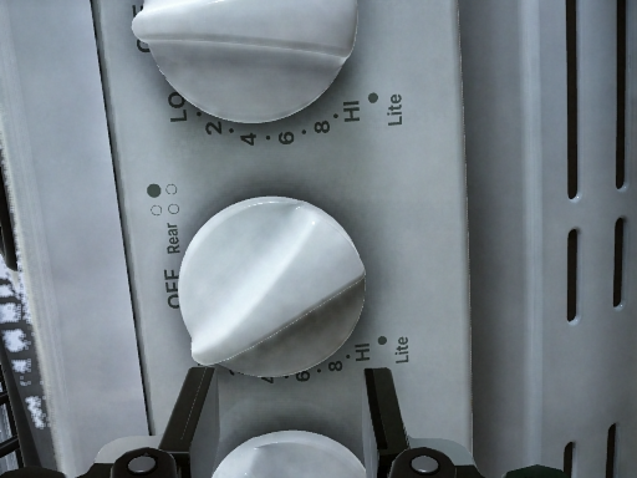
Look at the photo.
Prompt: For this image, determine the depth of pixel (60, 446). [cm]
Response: Approximately 22 cm.

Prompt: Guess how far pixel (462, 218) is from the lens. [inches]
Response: Approximately 8 in.

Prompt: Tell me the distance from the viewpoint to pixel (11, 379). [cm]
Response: Approximately 41 cm.

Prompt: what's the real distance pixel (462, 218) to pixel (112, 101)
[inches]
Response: Approximately 4 in.

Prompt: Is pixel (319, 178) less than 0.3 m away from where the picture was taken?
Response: Yes.

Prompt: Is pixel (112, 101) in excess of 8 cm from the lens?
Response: Yes.

